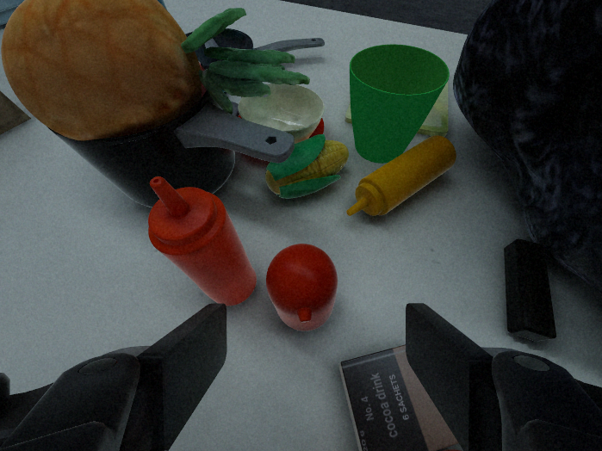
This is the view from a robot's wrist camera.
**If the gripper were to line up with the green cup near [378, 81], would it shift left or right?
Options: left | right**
right

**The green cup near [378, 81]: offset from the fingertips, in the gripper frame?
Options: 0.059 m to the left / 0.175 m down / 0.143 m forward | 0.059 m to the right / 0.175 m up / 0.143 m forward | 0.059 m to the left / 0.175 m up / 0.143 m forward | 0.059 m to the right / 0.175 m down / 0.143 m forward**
0.059 m to the right / 0.175 m up / 0.143 m forward

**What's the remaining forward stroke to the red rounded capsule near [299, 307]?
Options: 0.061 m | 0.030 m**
0.030 m

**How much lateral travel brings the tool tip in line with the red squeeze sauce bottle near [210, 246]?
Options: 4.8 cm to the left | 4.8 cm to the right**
4.8 cm to the left

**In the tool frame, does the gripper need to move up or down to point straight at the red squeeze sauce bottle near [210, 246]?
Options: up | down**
up

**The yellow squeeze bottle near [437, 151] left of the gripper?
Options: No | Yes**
No

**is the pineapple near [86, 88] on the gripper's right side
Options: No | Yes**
No

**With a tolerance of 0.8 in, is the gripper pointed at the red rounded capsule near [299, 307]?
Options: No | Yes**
Yes

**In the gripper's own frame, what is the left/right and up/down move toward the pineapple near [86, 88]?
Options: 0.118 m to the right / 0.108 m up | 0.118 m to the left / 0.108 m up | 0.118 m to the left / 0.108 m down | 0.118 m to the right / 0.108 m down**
0.118 m to the left / 0.108 m up

